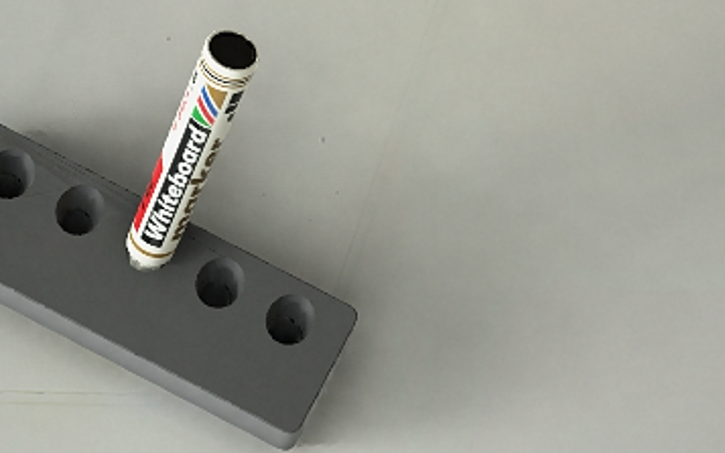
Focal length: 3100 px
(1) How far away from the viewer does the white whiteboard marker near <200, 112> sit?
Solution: about 95.8 cm
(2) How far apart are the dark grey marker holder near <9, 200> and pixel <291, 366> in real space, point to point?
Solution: about 10.8 cm
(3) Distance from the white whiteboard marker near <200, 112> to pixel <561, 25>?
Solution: about 17.9 cm
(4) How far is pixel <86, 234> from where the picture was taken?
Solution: about 102.2 cm
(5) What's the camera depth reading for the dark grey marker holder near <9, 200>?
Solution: about 102.3 cm
